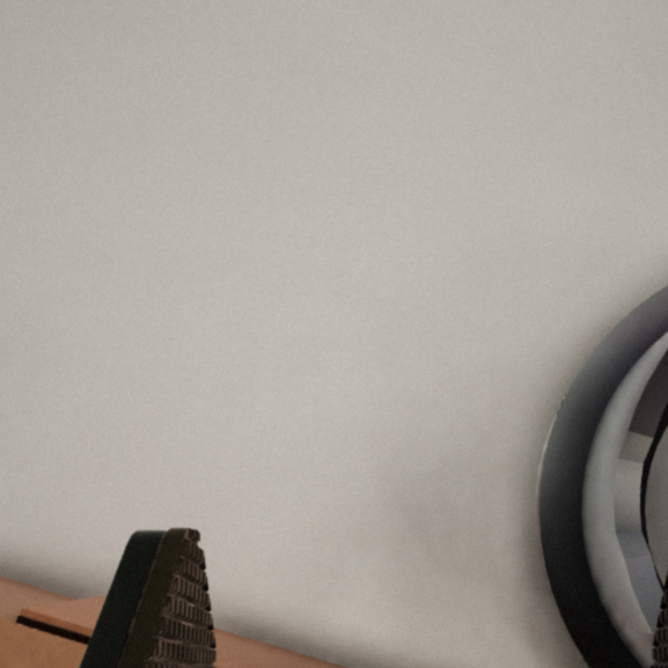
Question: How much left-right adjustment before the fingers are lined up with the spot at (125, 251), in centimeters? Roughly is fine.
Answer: left by 7

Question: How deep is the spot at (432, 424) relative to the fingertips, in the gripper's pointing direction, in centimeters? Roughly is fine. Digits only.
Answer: 14

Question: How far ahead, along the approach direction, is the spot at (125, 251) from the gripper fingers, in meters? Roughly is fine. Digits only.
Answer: 0.18

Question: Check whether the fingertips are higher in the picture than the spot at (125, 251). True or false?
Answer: False.

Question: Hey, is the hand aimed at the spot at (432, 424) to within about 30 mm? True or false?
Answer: False.

